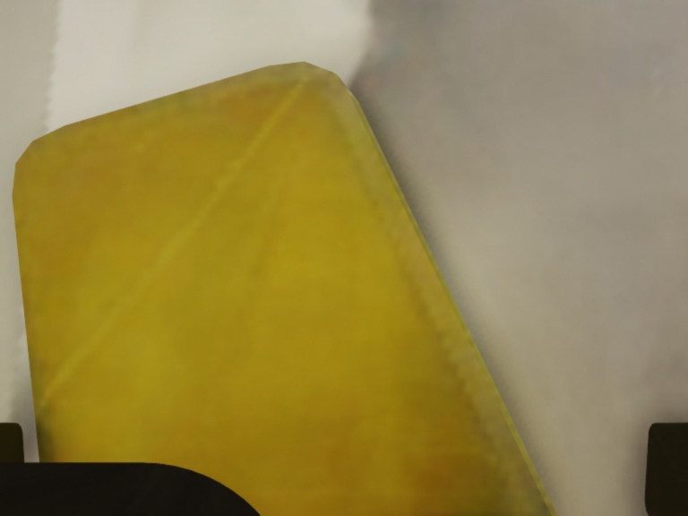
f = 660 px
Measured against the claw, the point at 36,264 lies left.
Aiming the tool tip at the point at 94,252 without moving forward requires 41 millimetres to the left and 32 millimetres up.
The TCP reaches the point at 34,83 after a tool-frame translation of 67 millimetres to the left, 66 millimetres up and 51 millimetres forward.
